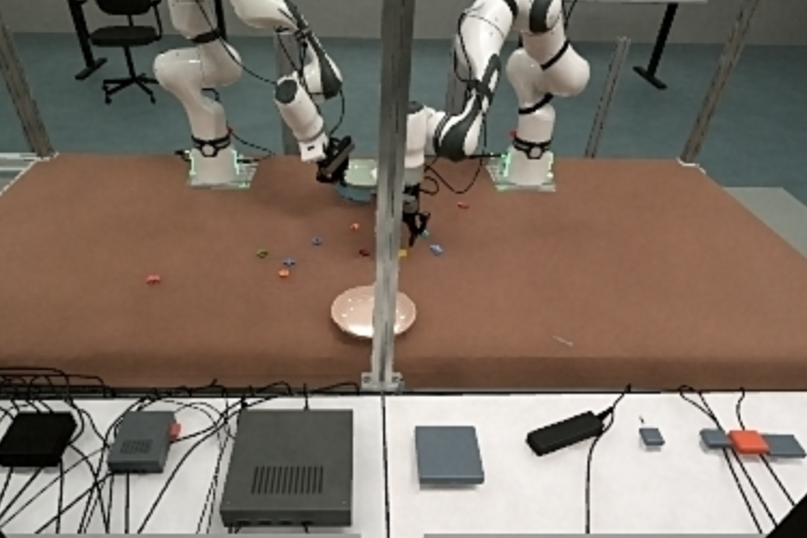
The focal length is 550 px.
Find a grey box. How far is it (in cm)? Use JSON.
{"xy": [138, 444], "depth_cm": 99.3}
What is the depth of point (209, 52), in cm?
159.5
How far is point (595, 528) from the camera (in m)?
0.925
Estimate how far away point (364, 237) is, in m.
1.604
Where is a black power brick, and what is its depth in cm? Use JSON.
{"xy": [564, 437], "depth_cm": 103.2}
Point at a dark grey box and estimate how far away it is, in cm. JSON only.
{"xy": [272, 468], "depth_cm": 94.6}
